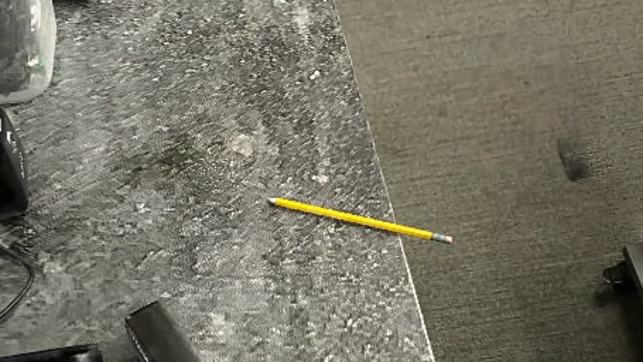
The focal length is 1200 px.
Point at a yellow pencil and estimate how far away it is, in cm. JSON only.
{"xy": [447, 238], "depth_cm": 115.2}
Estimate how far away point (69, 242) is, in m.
1.220
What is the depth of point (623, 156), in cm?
226.2
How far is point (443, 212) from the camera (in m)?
2.243
